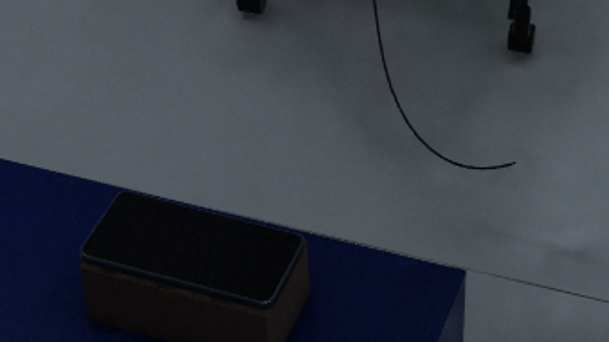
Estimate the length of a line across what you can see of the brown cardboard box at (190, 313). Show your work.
Actual span ≈ 16.5 cm
Edge pixels: (90, 319), (302, 307)
Span in the image = √((302 - 90)² + (319 - 307)²) = 212 px
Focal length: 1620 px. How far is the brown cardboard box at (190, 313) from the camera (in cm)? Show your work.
Depth = focal length × actual span / span in the image = 1620 × 16.5 / 212 = 126.1 cm
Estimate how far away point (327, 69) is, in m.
2.80
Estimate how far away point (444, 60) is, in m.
2.82
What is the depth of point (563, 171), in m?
2.62
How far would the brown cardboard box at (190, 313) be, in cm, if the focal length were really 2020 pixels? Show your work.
Depth = focal length × actual span / span in the image = 2020 × 16.5 / 212 = 157.2 cm
